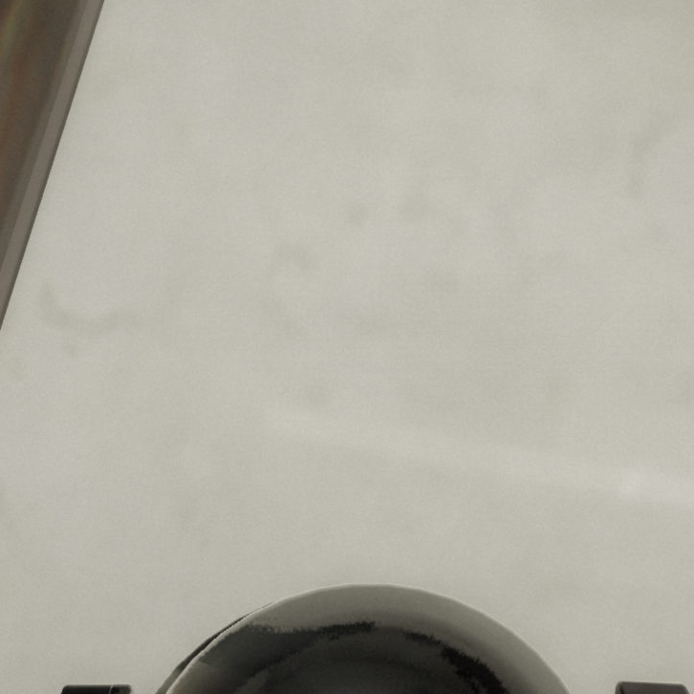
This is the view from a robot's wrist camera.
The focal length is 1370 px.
Taking depth into account, the spot at pixel (633, 24) and the spot at pixel (604, 583) are one hundred eight millimetres apart.
The nearer to the camera, of the spot at pixel (310, 668) and the spot at pixel (501, 44), is the spot at pixel (310, 668).
The spot at pixel (618, 179) lies at roughly two hundred thirty-nine millimetres from the camera.
Measured point to point, the spot at pixel (396, 500) and the spot at pixel (310, 668) are ninety-four millimetres apart.
